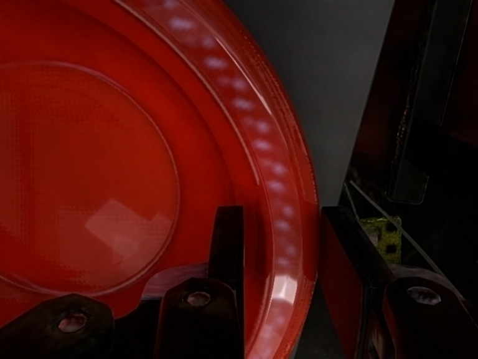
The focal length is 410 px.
The left-right offset of the point at (x=134, y=199) with respect to the end effector is 2.0 inches to the left.
The left-right offset of the point at (x=63, y=110) with respect to the end effector is 2.9 inches to the left.
The left-right offset of the point at (x=32, y=197) with respect to the end effector is 3.5 inches to the left.
Along the gripper's pointing direction, the point at (x=63, y=110) lies ahead of the fingertips by 1.7 inches.
For the fingertips to be even with the point at (x=32, y=197), the arm must advance 1.7 inches.
Only counting the approach direction, the point at (x=134, y=199) is forward of the fingertip plane by 1.7 inches.
